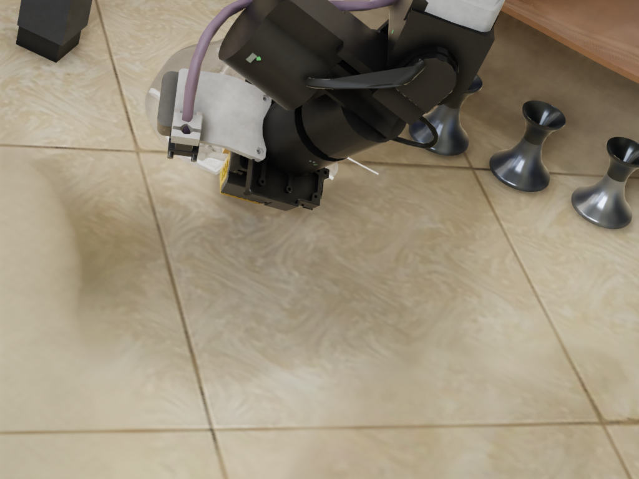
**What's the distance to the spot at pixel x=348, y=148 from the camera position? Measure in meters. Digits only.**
1.07

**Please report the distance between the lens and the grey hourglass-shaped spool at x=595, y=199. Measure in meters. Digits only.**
1.31

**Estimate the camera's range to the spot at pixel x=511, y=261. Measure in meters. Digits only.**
1.24

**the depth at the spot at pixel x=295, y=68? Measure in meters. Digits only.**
1.03

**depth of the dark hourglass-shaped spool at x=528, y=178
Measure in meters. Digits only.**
1.31

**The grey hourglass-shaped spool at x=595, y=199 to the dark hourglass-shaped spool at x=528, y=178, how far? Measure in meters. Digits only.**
0.06

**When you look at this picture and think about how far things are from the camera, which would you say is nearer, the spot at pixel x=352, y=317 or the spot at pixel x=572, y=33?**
spot at pixel x=352, y=317

